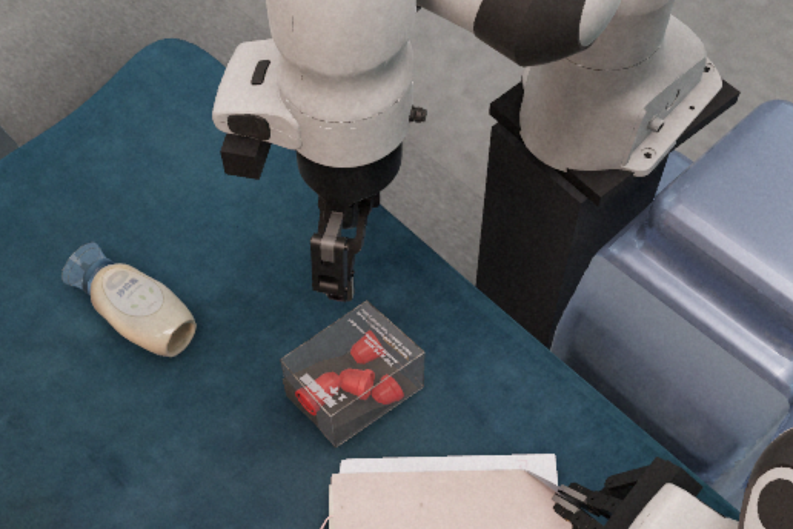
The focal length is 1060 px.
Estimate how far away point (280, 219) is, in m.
1.178
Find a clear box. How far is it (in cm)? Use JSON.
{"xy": [358, 388], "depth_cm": 99.6}
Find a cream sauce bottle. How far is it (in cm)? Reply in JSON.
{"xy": [132, 292], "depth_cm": 110.1}
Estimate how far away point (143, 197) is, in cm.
121.5
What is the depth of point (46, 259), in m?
1.197
